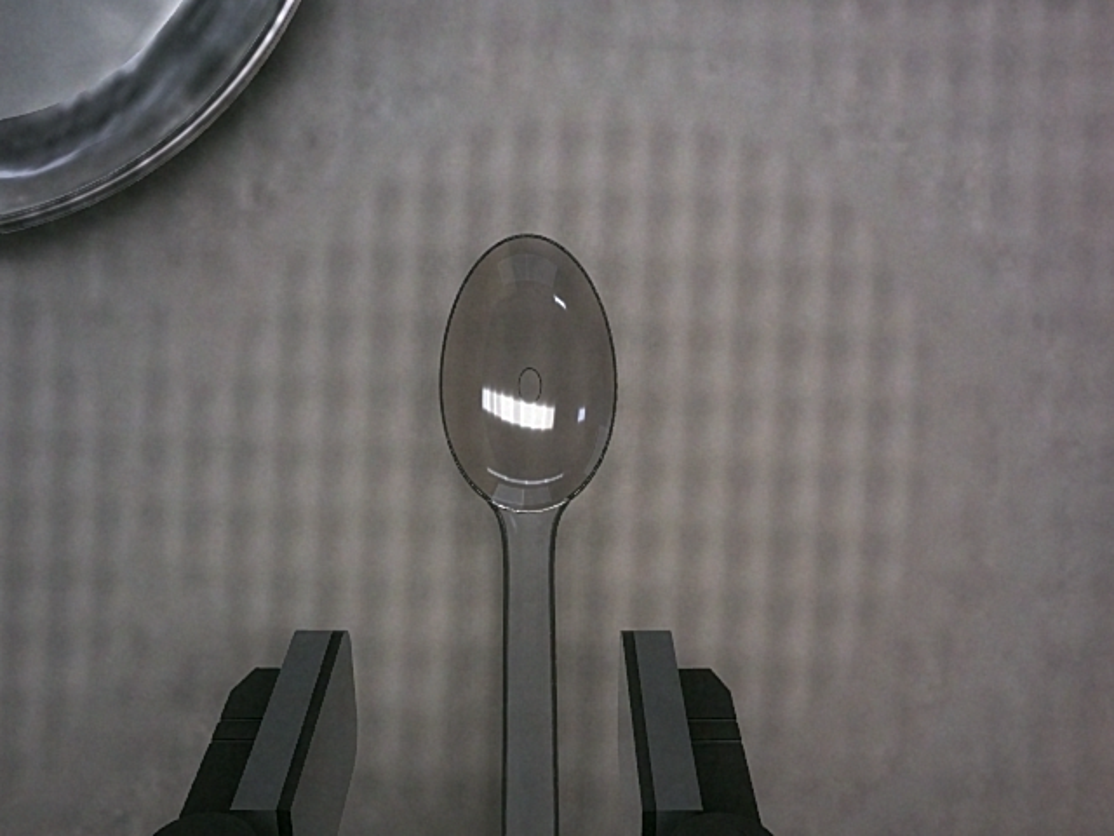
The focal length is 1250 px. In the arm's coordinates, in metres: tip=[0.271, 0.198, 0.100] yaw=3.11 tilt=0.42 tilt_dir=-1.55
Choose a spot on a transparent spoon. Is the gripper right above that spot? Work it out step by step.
Transparent spoon: pixel (545, 342)
Going straight down, the gripper lands at: (504, 644)
Error right in the picture ≈ 0.007 m
Error up in the picture ≈ 0.052 m
Picture right, in the arm's axes = (cos(yaw), sin(yaw)) = (cos(3.11), sin(3.11)) = (-1.000, 0.032)
Picture up, in the arm's axes = (-sin(yaw), cos(yaw)) = (-0.032, -1.000)
Move = error right × picture right + error up × picture up = 0.007 × (-1.000, 0.032) + 0.052 × (-0.032, -1.000) = (-0.009, -0.052) m
New position = tip + move = (0.271, 0.198) + (-0.009, -0.052) = (0.262, 0.146) m
Distance to move = √((-0.009)² + (-0.052)²) = 0.053 m
Lined up (within 0.02 m)? 0.053 ≥ 0.02, so no
